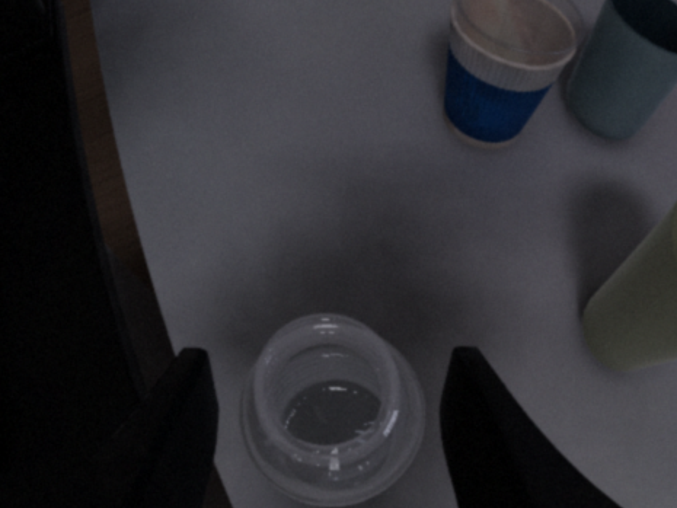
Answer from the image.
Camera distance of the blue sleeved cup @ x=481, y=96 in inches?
10.9
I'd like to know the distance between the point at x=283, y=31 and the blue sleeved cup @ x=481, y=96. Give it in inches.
7.2
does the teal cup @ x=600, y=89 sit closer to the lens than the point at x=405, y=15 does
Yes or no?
yes
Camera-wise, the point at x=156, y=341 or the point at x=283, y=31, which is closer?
point at x=283, y=31
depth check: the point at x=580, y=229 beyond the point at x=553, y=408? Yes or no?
yes
